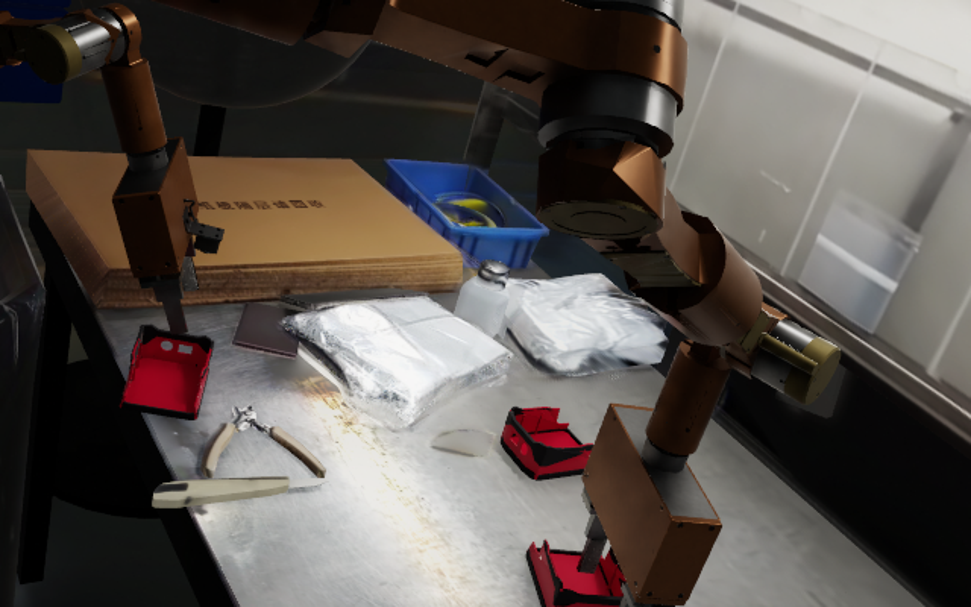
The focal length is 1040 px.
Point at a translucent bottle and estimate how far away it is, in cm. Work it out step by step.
Location: (471, 299)
Endpoints: (458, 297), (503, 315)
Size in the image = sqrt((503 - 458)**2 + (315 - 297)**2) = 48 px
Physical size ~ 6.3 cm
Distance = focal length * physical size / size in the image = 1040 * 6.3 / 48 = 136.5 cm
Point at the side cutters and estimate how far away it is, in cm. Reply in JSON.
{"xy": [296, 448], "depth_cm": 104.0}
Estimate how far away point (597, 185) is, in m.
0.453
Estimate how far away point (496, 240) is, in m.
1.552
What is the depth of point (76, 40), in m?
0.888
